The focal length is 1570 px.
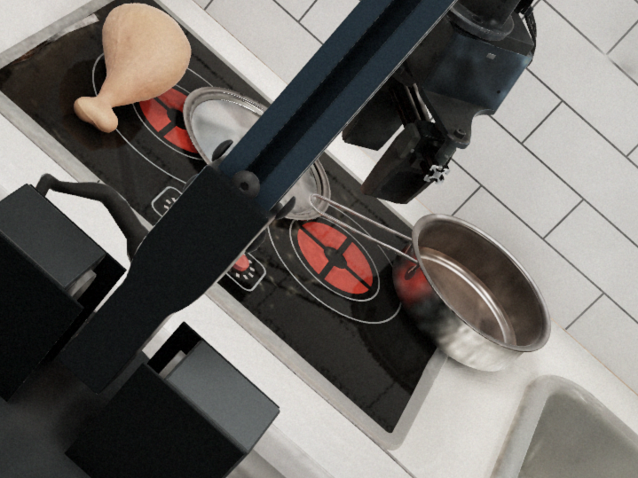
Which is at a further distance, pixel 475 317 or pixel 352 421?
pixel 475 317

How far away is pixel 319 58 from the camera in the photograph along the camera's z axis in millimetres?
451

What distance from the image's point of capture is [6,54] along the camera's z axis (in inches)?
31.18

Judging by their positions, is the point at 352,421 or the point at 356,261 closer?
the point at 352,421

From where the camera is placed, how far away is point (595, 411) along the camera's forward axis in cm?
92.2

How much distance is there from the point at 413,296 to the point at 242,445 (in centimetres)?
39.1

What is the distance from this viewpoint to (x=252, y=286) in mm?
788

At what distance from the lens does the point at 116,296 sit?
1.537ft

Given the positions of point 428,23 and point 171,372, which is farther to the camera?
point 171,372

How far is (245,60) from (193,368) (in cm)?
49.5

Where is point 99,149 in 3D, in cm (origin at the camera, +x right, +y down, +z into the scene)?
(-11.0, -4.5, 78.7)

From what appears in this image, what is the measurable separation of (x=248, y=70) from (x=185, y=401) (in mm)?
502

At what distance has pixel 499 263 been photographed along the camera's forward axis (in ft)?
3.02

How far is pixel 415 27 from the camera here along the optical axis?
44.5cm

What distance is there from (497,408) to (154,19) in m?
0.28

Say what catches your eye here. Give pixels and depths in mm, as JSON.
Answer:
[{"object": "silver pot", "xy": [494, 299], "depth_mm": 925}, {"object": "toy chicken drumstick", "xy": [147, 44], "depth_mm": 811}]

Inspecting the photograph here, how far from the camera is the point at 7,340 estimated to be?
19.03 inches

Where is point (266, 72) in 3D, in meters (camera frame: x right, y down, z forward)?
(-0.032, -0.102, 0.962)
